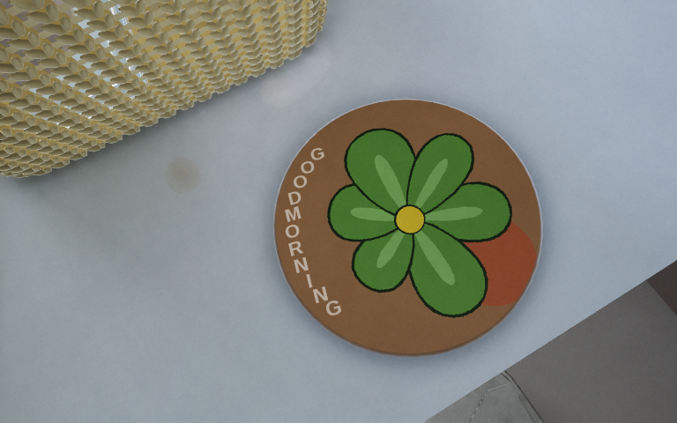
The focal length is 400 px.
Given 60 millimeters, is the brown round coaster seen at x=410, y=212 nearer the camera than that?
no
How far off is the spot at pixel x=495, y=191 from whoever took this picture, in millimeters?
145 millimeters
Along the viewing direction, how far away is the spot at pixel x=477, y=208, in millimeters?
144 millimeters
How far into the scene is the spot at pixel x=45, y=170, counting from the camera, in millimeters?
170 millimeters
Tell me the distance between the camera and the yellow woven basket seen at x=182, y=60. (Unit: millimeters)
142 millimeters
